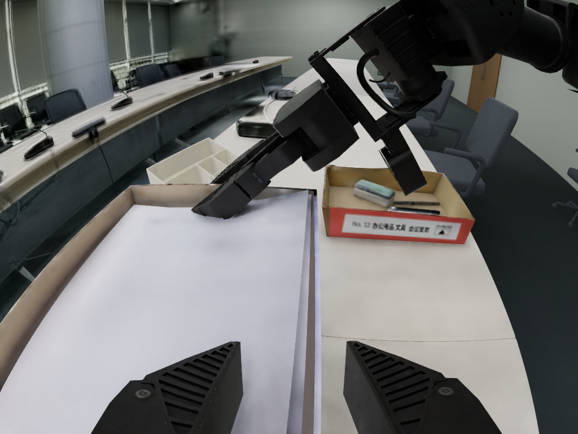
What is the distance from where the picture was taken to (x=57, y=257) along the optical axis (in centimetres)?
20.4

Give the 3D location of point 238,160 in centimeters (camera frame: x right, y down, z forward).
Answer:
(-5.7, -6.4, 32.1)

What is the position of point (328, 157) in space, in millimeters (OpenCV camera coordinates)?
(34, -50, 239)

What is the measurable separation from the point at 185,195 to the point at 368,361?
0.282 meters

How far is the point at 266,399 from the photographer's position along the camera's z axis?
0.117 metres

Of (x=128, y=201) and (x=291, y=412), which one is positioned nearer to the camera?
(x=291, y=412)

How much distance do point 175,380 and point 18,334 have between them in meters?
0.201

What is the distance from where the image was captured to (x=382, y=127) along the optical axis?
0.263 metres

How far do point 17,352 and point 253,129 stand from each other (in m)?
1.052

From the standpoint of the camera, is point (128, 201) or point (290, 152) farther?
point (128, 201)

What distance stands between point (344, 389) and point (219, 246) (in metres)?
0.154

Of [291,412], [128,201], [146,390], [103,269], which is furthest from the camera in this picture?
[128,201]

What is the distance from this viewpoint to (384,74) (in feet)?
0.803

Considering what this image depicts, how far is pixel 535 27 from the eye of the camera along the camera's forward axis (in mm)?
189

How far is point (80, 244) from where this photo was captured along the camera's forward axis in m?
0.236

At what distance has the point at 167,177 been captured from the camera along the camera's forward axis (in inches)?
25.91

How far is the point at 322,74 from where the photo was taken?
0.749 feet
